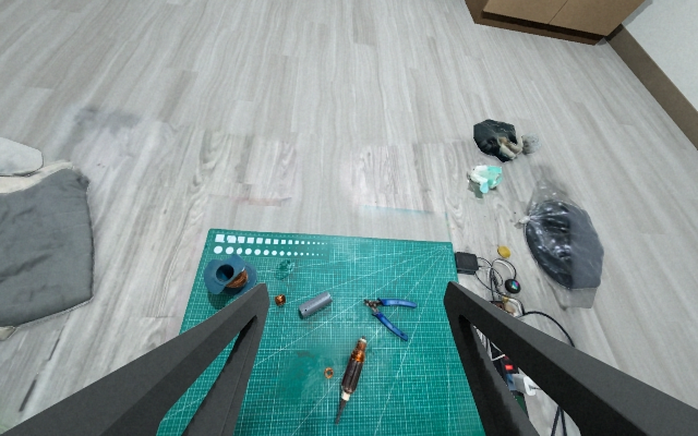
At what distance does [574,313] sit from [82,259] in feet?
5.476

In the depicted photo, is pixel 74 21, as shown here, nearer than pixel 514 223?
No

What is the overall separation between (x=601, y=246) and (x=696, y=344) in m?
0.473

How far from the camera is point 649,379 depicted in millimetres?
757

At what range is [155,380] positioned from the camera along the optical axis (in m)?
0.049

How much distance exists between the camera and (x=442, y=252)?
0.555 meters

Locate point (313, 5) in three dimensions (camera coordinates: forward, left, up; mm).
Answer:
(1413, 233, 1394)

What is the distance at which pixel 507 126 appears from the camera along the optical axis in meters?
1.173

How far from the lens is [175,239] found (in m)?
0.718

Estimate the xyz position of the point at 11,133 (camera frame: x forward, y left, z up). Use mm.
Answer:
(781, 1227, 307)

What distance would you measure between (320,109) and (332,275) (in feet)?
2.854

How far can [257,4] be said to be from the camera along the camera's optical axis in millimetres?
1327

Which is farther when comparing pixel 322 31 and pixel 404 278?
pixel 322 31

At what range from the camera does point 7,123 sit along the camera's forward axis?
794 millimetres

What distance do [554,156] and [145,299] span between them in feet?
6.173

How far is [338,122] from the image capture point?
1033mm

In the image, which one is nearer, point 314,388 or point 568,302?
point 314,388

